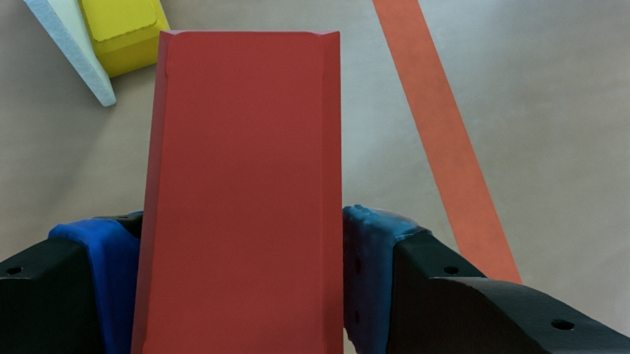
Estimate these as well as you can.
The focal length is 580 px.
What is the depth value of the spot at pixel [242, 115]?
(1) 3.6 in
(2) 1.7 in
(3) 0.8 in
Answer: (1) 3.6 in
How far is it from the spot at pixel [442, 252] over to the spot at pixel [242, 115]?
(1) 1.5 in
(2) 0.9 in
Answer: (1) 1.5 in
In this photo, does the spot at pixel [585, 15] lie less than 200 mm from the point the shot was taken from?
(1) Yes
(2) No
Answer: (2) No
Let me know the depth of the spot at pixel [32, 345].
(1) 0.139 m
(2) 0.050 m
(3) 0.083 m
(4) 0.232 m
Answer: (3) 0.083 m
